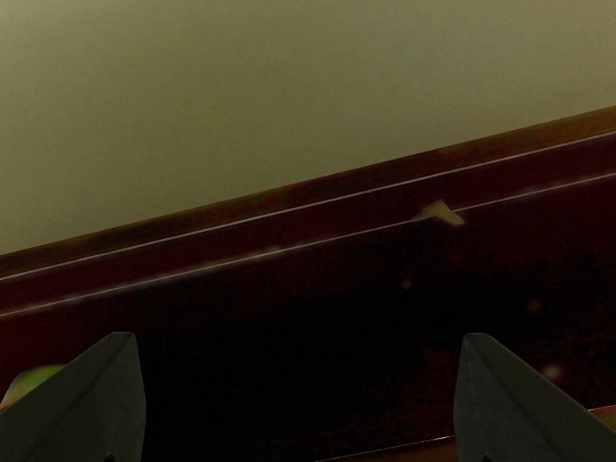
1. What's the depth of the bent olive scrap at <439, 204> in this frame?
47.0 centimetres
2. From where this photo was taken, how far away is the spot at <141, 442>?
9.3 centimetres
3. Can you tell how far the spot at <125, 461> is from the camera?
8.5 centimetres
4. How far is the spot at <559, 393> away from the bent olive scrap at <439, 204>?
40.7 centimetres
5. The spot at <34, 432> or the spot at <135, 362>: which one is nearer the camera?
the spot at <34, 432>
6. Compute the depth of the spot at <473, 387> in camera coordinates.
8.4 centimetres
7. Please tell me the depth of the spot at <559, 393> as seen from the camera.
7.0 centimetres
